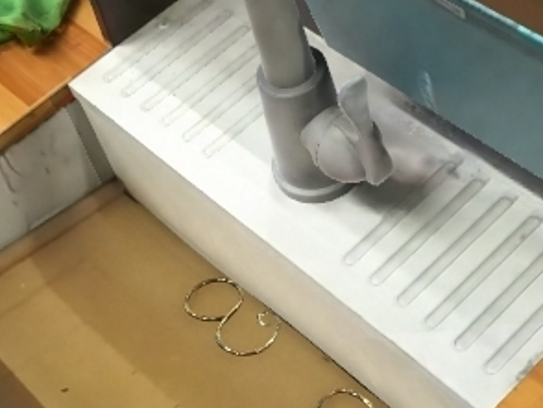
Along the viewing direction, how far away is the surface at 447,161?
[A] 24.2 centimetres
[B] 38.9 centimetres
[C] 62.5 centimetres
[C] 62.5 centimetres

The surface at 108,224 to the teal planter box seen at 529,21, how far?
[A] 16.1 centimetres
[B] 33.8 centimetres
[B] 33.8 centimetres

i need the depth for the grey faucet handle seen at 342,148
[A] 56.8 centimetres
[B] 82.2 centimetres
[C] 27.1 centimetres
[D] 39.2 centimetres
[A] 56.8 centimetres

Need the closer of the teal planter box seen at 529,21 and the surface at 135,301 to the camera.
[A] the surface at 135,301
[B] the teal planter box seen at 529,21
[B] the teal planter box seen at 529,21

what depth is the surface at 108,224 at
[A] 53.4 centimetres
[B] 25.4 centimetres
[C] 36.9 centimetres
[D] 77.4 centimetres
[D] 77.4 centimetres

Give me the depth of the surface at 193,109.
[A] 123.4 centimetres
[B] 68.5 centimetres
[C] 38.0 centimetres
[B] 68.5 centimetres

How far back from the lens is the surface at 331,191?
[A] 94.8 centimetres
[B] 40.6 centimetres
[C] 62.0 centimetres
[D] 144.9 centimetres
[C] 62.0 centimetres

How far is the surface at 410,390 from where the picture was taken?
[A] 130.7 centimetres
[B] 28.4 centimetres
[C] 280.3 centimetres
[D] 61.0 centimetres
[D] 61.0 centimetres

